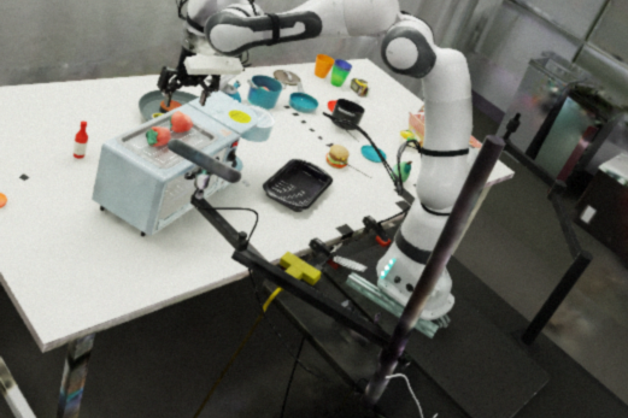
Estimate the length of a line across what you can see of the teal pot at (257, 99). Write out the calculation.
True size ≈ 11.0 cm
Opposite edges: (249, 86), (279, 96)
Size in pixels = √((279 − 249)² + (96 − 86)²) = 32 px
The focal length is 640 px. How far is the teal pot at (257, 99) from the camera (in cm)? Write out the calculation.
Depth = focal length × true size ÷ size in pixels = 640 × 11.0 ÷ 32 = 220.0 cm
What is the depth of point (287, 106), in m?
2.373
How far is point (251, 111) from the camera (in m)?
1.841
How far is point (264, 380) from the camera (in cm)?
228.9
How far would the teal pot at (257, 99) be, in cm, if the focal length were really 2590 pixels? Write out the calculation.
Depth = focal length × true size ÷ size in pixels = 2590 × 11.0 ÷ 32 = 890.3 cm
